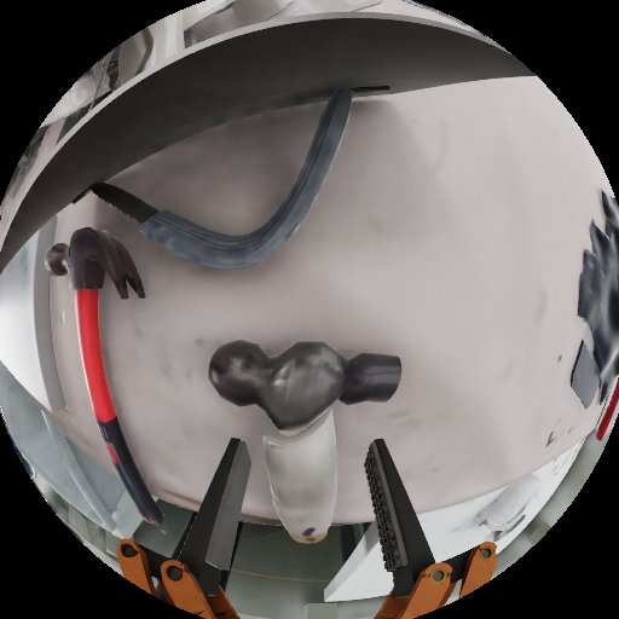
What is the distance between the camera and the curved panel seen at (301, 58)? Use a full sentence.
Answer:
The curved panel seen at (301, 58) has a depth from the camera of 2.9 cm.
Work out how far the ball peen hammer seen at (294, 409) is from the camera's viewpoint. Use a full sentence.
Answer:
The camera is separated from the ball peen hammer seen at (294, 409) by 8.4 cm.
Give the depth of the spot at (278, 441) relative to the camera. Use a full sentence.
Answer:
The spot at (278, 441) appears at a camera distance of 8.6 cm.
